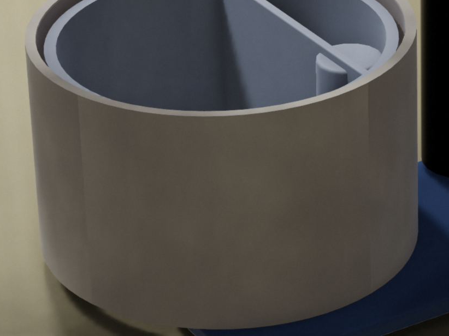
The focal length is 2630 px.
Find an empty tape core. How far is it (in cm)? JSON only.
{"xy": [128, 213], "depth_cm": 52.1}
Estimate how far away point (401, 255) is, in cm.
54.2
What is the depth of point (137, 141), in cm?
51.2
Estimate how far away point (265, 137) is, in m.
0.51
